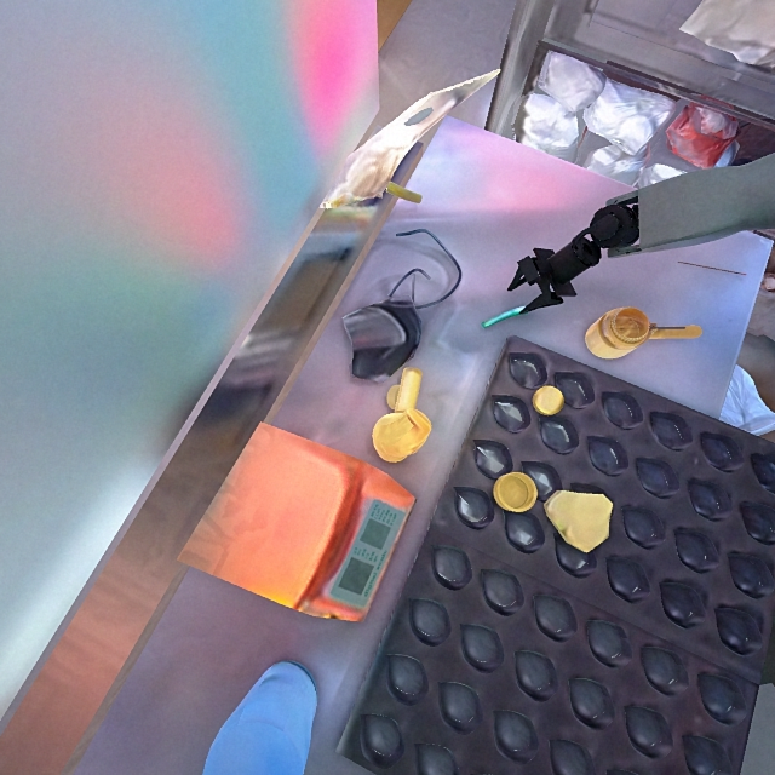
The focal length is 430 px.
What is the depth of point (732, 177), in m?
0.57
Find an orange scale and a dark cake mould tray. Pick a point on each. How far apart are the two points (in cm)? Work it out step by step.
Orange scale: at (267, 534), depth ~ 71.8 cm
Dark cake mould tray: at (673, 590), depth ~ 78.1 cm
Difference across the image ~ 72.5 cm
Depth difference = 78.1 - 71.8 = 6.3 cm
Total distance = sqrt(difference across the image**2 + depth difference**2) = sqrt(72.5**2 + 6.3**2) = 72.8 cm
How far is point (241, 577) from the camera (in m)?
0.70
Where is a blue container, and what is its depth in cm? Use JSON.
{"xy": [256, 746], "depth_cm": 55.6}
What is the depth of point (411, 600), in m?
0.78
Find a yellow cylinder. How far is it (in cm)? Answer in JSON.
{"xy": [401, 403], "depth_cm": 82.9}
